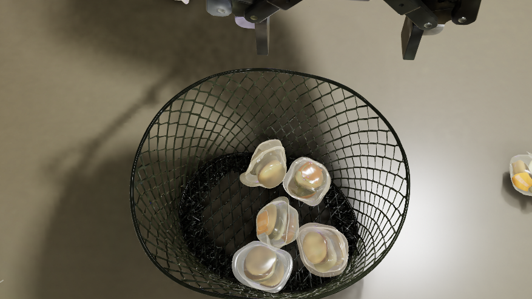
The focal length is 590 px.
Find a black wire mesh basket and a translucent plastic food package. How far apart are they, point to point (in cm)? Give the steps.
Black wire mesh basket: pixel (204, 267), depth ~ 47.4 cm
Translucent plastic food package: pixel (257, 268), depth ~ 45.7 cm
Gap across the image ~ 4.4 cm
Depth gap = 47.4 - 45.7 = 1.7 cm
Distance = sqrt(gap across the image**2 + depth gap**2) = sqrt(4.4**2 + 1.7**2) = 4.7 cm
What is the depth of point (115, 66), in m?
0.589
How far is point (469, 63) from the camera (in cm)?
61.3
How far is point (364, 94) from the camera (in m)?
0.586
